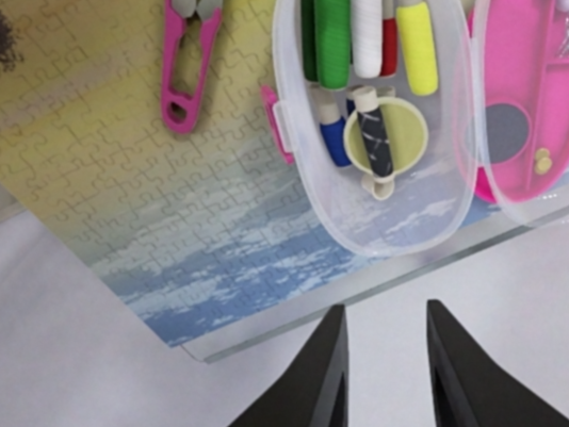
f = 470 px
Please report the distance between the lens and the white thread spool at column 368, row 47. -> 21.7 centimetres
How far into the scene is the blue thread spool at column 329, row 108, counting from the camera? -> 25.0 centimetres
Which is further into the scene, the surface at column 82, row 140 or the green thread spool at column 338, row 2? -> The surface at column 82, row 140
At what distance from the camera does the black thread spool at column 367, row 102 appear? -> 22.9 centimetres
